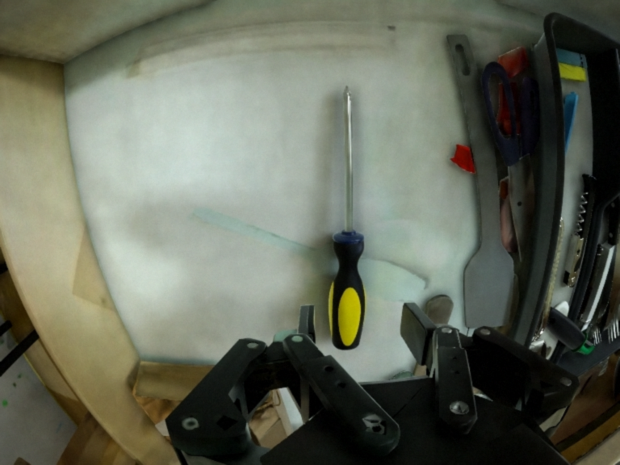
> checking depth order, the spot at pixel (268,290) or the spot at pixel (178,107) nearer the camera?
spot at pixel (178,107)
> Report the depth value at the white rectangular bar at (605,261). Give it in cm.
20.2
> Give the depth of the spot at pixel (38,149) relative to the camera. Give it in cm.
14.6
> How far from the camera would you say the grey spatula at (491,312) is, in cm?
22.9
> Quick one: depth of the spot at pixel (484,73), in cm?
15.7
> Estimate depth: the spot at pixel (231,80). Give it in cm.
17.5
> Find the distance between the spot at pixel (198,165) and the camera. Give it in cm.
19.4
